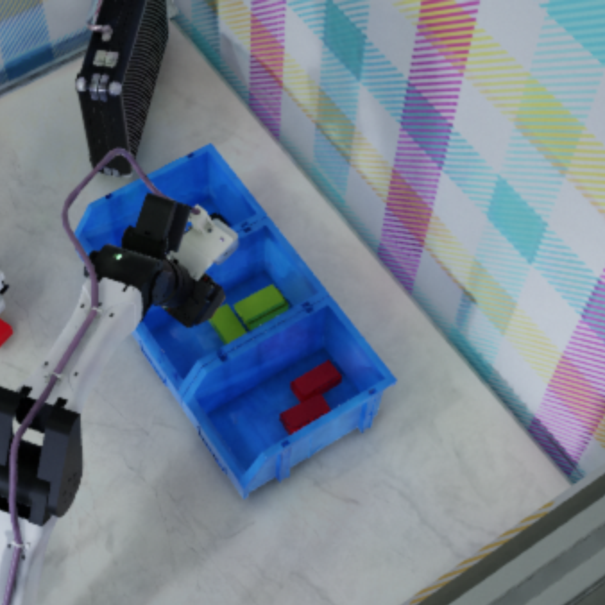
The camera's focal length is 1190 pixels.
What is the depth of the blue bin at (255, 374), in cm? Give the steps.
Physical size ≈ 24.9 cm
Edge pixels: (206, 446), (370, 346)
Size in pixels = √((370 - 206)² + (446 - 346)²) = 192 px
Distance from the camera = focal length × physical size / size in pixels = 1190 × 24.9 / 192 = 154.3 cm
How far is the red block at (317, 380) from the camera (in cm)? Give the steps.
Physical size ≈ 6.5 cm
Edge pixels: (295, 394), (336, 370)
Size in pixels = √((336 - 295)² + (394 - 370)²) = 48 px
Distance from the camera = focal length × physical size / size in pixels = 1190 × 6.5 / 48 = 161.1 cm
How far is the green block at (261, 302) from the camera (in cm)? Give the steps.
Physical size ≈ 6.7 cm
Edge pixels: (238, 314), (279, 293)
Size in pixels = √((279 - 238)² + (314 - 293)²) = 46 px
Distance from the camera = focal length × physical size / size in pixels = 1190 × 6.7 / 46 = 173.3 cm
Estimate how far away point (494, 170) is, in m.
1.402
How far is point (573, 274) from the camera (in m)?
1.367
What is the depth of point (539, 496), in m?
1.555
